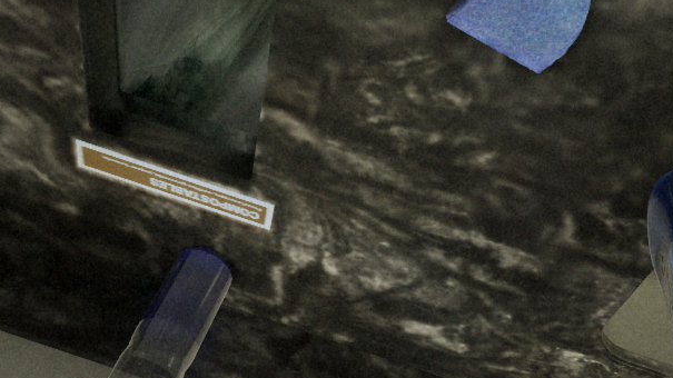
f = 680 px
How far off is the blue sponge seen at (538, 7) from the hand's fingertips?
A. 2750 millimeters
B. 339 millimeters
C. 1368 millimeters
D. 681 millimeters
B
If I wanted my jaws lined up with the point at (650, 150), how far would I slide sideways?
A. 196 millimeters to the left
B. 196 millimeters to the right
B
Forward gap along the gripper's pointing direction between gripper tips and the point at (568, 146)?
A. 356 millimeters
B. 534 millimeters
A
